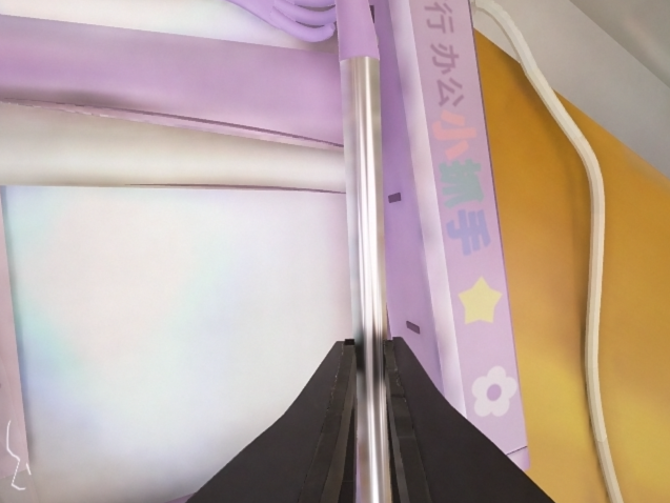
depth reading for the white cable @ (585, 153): 204 mm
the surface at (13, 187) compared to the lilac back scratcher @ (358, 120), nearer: the lilac back scratcher @ (358, 120)
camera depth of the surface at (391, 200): 159 mm
